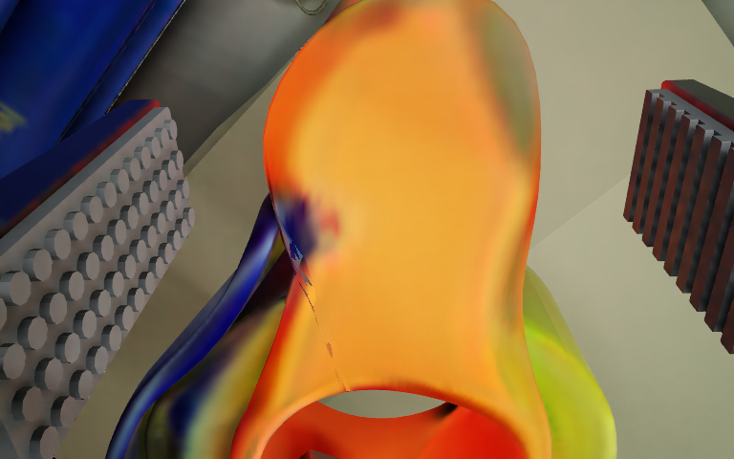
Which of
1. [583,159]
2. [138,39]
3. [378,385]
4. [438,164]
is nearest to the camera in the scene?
[438,164]

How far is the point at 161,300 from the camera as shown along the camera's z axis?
11.51 inches

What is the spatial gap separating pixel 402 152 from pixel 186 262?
0.204 metres

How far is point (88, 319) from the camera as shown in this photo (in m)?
0.066

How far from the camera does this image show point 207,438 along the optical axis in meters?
0.138

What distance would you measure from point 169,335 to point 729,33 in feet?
0.949

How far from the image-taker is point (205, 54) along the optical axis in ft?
0.806

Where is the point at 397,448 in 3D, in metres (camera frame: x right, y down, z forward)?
(0.010, 0.074, 0.199)

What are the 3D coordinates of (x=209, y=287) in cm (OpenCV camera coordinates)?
(-7.7, 2.8, 28.8)

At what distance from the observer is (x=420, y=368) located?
0.417 ft

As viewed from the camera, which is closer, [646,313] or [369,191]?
[369,191]

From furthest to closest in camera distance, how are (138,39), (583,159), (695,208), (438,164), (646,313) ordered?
(646,313), (583,159), (138,39), (438,164), (695,208)

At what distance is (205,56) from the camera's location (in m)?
0.246

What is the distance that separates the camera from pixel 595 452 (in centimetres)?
14.8

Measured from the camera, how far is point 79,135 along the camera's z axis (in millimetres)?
79

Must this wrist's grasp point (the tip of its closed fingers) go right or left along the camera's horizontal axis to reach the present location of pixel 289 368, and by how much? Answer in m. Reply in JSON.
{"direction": "left", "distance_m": 0.023}

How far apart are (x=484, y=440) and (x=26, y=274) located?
15.6cm

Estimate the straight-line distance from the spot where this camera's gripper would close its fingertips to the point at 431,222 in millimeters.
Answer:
15

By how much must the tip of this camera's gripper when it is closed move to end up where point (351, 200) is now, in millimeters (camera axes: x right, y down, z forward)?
(-10, 10, 1)

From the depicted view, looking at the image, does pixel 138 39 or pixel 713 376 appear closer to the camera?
pixel 138 39

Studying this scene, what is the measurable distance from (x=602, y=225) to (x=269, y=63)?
0.540ft

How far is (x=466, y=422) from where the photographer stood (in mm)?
194

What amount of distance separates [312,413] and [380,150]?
126 millimetres

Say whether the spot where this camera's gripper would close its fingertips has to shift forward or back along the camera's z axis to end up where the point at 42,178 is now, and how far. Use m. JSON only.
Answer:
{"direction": "back", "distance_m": 0.038}

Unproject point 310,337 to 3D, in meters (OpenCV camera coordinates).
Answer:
(-0.012, 0.022, 0.122)

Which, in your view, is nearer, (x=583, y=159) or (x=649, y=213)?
(x=649, y=213)
